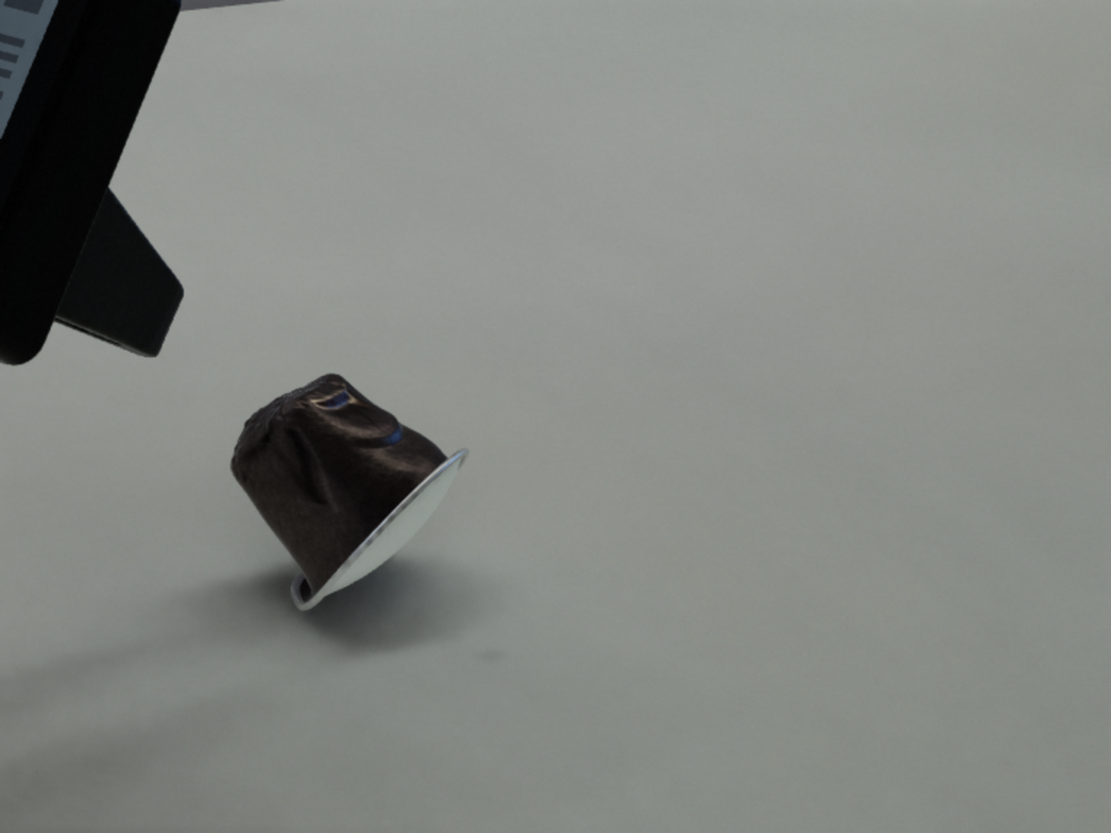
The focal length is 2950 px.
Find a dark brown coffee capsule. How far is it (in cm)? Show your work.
Pixel: (330, 511)
Opposite edges: (298, 387), (396, 550)
Size in pixels = √((396 - 298)² + (550 - 387)²) = 190 px
Physical size ≈ 3.0 cm
Depth = focal length × physical size / size in pixels = 2950 × 3.0 / 190 = 46.6 cm
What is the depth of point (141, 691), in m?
0.442
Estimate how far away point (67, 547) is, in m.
0.489
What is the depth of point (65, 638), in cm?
45.7
